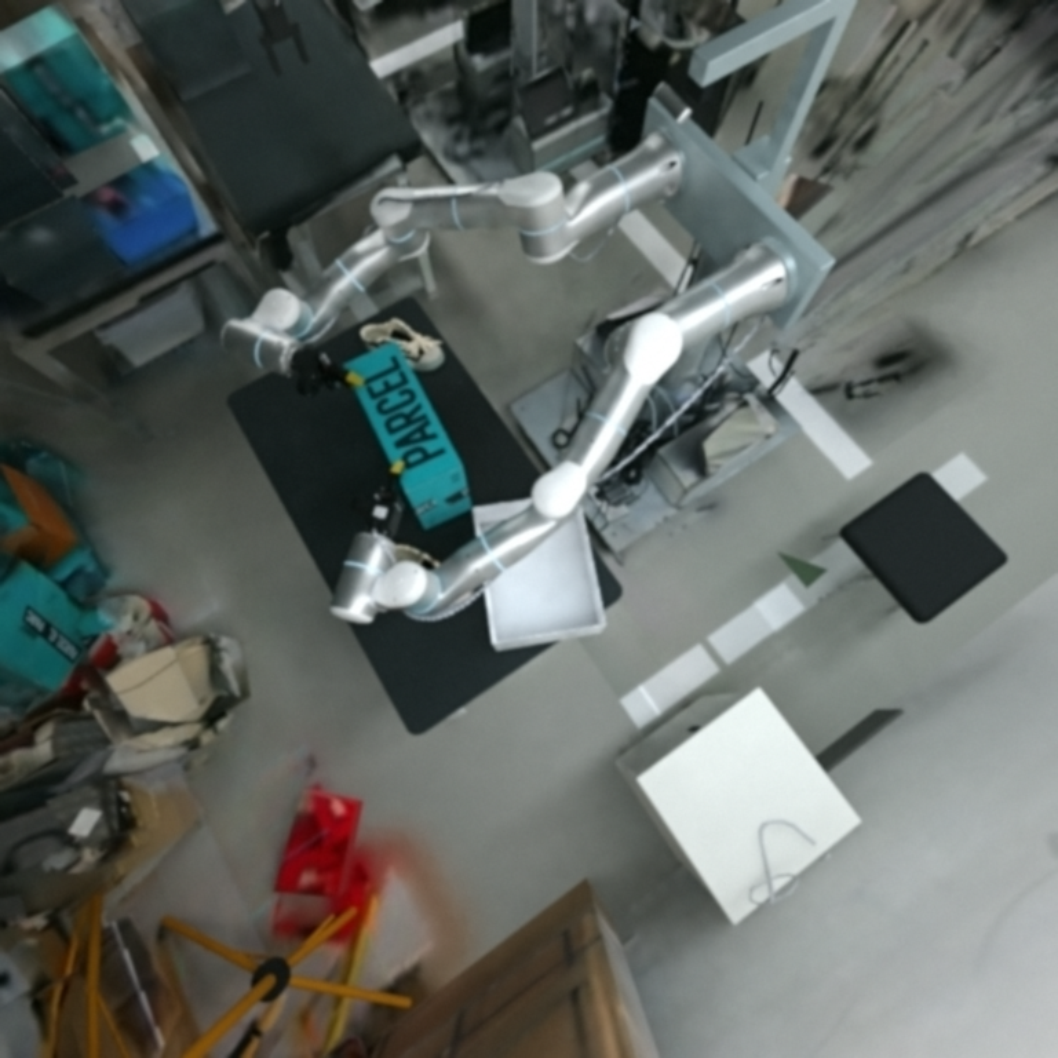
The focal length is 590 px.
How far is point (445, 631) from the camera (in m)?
1.612
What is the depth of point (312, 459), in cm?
177.6
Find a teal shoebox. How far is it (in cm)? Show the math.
Position in the image: (396, 383)
Opposite edges: (370, 352), (452, 516)
Size in the image = √((452 - 370)² + (516 - 352)²) = 183 px
Actual size ≈ 48.3 cm
Distance = focal length · actual size / size in the image = 590 · 48.3 / 183 = 155.7 cm
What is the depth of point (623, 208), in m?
1.469
